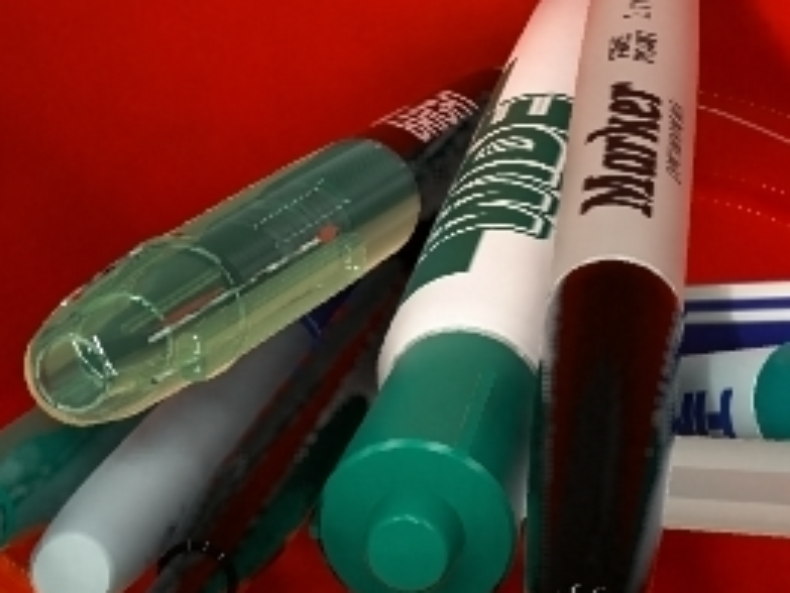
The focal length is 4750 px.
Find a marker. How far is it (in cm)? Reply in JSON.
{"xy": [655, 95], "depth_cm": 44.2}
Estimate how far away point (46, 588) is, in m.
0.367
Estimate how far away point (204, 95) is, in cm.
48.1
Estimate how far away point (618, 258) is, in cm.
41.4
